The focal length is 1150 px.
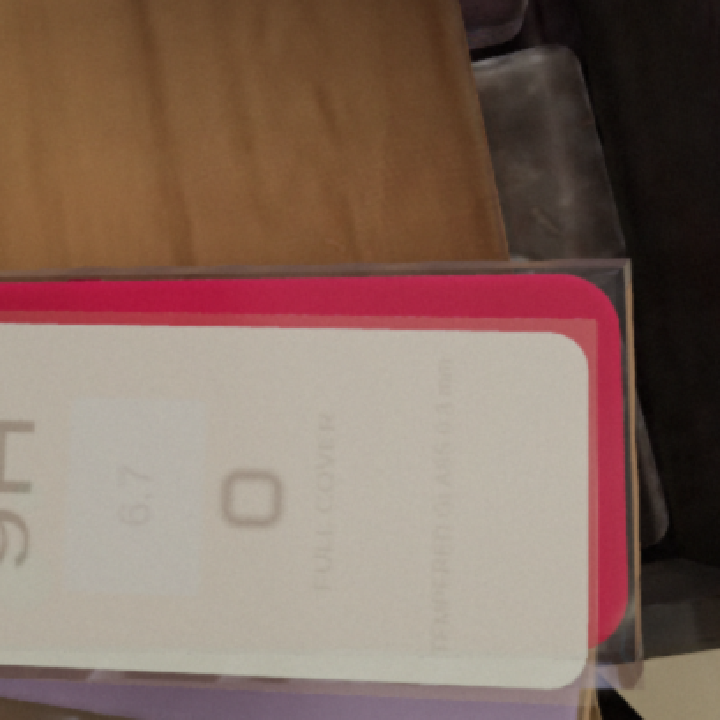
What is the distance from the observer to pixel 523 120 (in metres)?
0.422

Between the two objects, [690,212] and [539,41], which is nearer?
[690,212]

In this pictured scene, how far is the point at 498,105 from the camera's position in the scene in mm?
423

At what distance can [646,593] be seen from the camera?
34.3cm

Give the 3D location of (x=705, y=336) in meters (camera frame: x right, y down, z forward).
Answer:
(0.104, -0.007, 0.354)

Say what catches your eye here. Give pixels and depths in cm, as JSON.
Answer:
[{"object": "white screen protector packet", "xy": [205, 555], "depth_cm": 24.5}, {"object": "pink phone case", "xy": [447, 290], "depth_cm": 25.1}]

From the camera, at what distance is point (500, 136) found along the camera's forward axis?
0.421m

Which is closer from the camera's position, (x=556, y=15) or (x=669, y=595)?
(x=669, y=595)

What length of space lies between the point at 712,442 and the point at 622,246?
0.280 feet

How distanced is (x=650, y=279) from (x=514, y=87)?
0.280ft

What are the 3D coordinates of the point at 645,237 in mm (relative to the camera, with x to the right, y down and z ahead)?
(99, -43, 406)

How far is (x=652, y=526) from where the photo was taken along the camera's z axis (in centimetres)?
40.7

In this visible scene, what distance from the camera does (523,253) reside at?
0.416m

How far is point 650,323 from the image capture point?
1.371ft

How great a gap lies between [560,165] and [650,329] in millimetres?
67

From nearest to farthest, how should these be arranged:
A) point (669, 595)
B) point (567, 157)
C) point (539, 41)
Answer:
1. point (669, 595)
2. point (567, 157)
3. point (539, 41)

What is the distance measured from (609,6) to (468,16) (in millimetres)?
53

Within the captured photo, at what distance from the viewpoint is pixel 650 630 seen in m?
0.315
